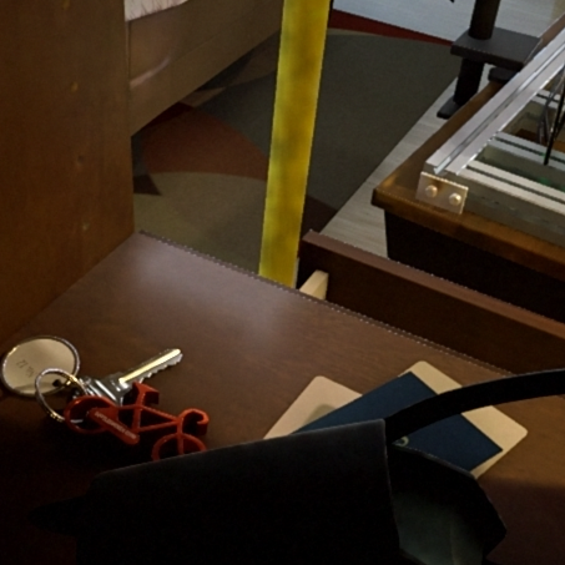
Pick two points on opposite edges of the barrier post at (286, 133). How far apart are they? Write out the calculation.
Actual size ≈ 6.1 cm
Endpoints: (272, 132), (311, 137)
Size in the image = sqrt((311 - 272)^2 + (137 - 132)^2) = 39 px
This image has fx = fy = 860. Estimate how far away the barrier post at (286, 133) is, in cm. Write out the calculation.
Distance from the camera = focal length * actual size / size in the image = 860 * 6.1 / 39 = 134.5 cm
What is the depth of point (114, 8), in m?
0.336
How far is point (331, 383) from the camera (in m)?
0.348
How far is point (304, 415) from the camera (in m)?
0.334
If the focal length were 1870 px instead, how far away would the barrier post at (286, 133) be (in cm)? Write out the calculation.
Distance from the camera = focal length * actual size / size in the image = 1870 * 6.1 / 39 = 292.5 cm
